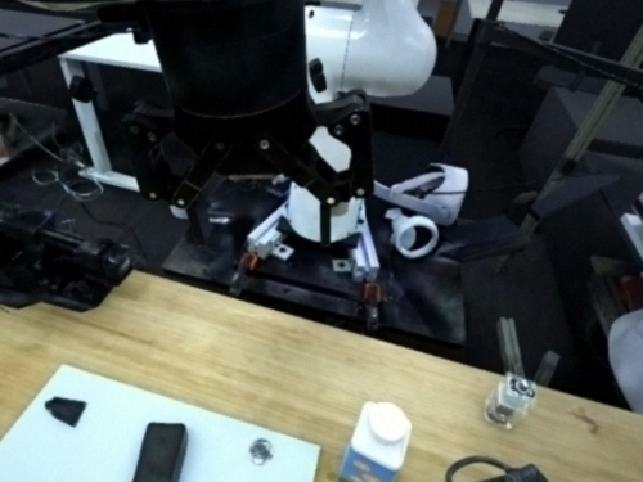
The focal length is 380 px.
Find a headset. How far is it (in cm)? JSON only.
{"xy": [440, 208], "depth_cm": 84.2}
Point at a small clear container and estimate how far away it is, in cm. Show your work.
Location: (499, 411)
Endpoints: (489, 393), (531, 409)
Size in pixels = √((531 - 489)² + (409 - 393)²) = 45 px
Physical size ≈ 5.9 cm
Distance from the camera = focal length × physical size / size in pixels = 380 × 5.9 / 45 = 49.8 cm
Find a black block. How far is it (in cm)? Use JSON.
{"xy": [157, 447], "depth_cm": 46.3}
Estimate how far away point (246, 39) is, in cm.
15.8
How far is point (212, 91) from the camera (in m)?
0.173
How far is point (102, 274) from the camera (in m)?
0.611
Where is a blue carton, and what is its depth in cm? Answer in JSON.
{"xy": [371, 473], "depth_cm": 41.3}
